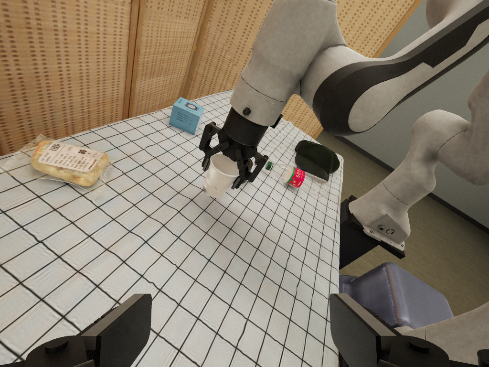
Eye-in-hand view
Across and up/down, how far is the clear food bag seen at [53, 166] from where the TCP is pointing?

The move is 0.336 m left and 0.124 m up.

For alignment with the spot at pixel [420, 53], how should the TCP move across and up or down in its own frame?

Just 0.209 m right and 0.231 m up.

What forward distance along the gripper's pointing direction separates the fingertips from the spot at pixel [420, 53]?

Approx. 0.121 m.

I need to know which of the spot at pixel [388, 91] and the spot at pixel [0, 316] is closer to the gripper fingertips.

It's the spot at pixel [388, 91] that's closer.

